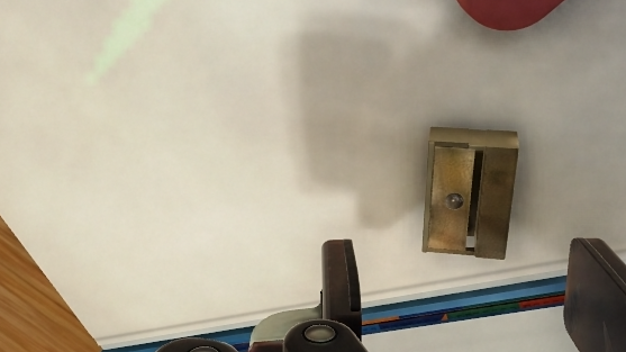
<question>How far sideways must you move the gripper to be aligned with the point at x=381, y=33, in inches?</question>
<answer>Something like 0.7 in left.</answer>
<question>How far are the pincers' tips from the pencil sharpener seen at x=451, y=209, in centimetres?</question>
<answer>Close to 1.7 cm.</answer>
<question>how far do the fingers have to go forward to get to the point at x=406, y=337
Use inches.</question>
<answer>1.2 in.</answer>
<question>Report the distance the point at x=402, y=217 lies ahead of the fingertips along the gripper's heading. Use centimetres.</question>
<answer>About 2.5 cm.</answer>
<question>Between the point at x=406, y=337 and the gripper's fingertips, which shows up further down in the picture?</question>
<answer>The point at x=406, y=337 is further down in the picture.</answer>
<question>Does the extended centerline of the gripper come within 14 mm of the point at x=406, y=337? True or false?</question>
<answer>false</answer>
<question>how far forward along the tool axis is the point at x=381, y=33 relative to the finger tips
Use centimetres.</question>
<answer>That'd be 1.1 cm.</answer>
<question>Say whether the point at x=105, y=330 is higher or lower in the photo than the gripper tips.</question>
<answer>In the photo, the point at x=105, y=330 appears lower than the gripper tips.</answer>
